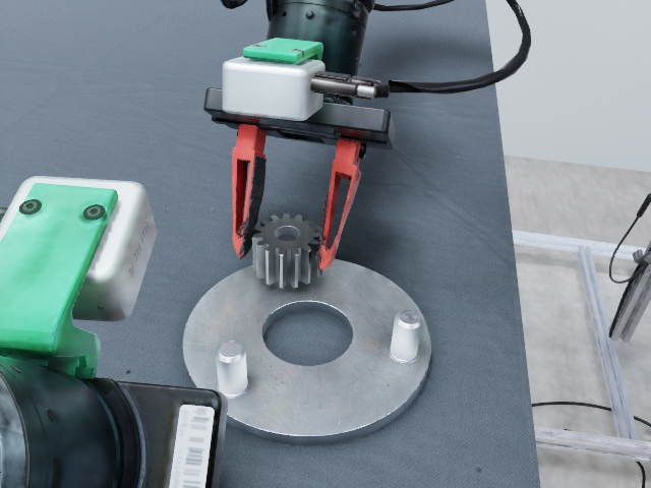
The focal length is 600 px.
[request] What distance is the gear at (270, 258) from the camera at? Answer in cm. Round it. Don't use digits.
[reply] Thirty-five centimetres
[request] Depth ordering question: the spot at (317, 36) in front of the spot at (483, 156) relative to the camera?
[reply] Yep
[request] Which is nearer to the camera, would you say: the spot at (410, 484) or the round metal plate at (234, 313)?
[reply] The spot at (410, 484)
[request] What depth does the camera see the spot at (347, 357) at? Answer in cm. Round it. Don't use digits.
[reply] Thirty-two centimetres
[request] does the spot at (32, 436) sit closer to the lens than the spot at (170, 328) does
[reply] Yep
[request] What's the depth of the spot at (583, 352) in this frame? Answer in cm. Round it. Don't use digits.
[reply] One hundred fifty-eight centimetres
[request] how far between the spot at (583, 352) and the gear at (270, 258)
Answer in cm. Round it. Don't use digits.
[reply] One hundred forty-four centimetres
